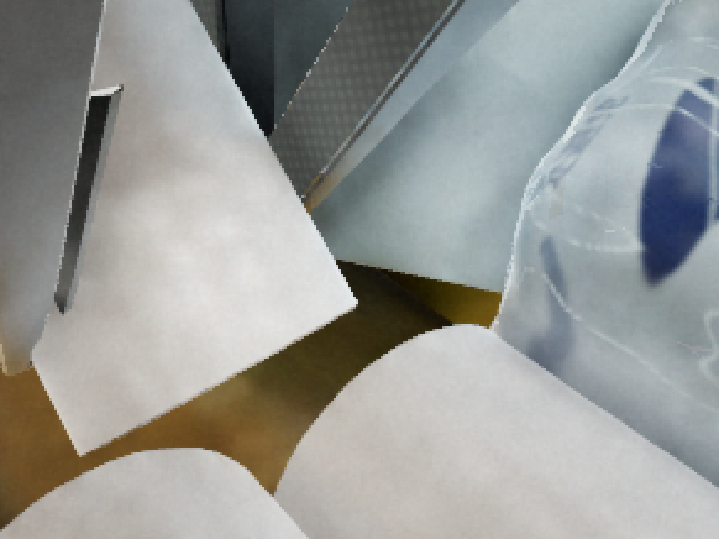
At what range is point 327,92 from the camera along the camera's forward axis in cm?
10.4

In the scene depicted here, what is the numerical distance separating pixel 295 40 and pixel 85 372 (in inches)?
2.92

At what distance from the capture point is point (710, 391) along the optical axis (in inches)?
3.92

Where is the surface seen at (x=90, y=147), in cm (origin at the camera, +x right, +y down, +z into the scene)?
(-2.1, -0.9, 7.0)

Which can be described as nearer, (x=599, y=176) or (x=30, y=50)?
(x=30, y=50)

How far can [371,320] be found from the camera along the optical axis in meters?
0.19

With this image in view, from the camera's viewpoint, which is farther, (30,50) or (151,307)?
(151,307)

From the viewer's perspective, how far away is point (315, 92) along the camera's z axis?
4.17 inches

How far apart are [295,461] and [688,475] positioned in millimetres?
40

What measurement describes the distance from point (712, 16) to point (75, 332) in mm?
86

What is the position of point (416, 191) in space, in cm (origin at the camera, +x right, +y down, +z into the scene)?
(0.9, -1.3, 15.9)

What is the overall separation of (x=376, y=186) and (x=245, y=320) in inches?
2.71

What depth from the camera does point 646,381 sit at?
103 mm

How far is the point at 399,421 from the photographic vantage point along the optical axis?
10.3 centimetres

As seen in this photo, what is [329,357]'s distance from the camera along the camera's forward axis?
0.18m

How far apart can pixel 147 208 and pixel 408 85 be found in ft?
0.10

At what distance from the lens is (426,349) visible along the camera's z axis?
0.363ft

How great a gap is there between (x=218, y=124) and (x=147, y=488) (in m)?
0.04

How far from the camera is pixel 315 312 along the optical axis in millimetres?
103

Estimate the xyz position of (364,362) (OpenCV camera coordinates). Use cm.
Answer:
(0.1, 1.7, 17.6)
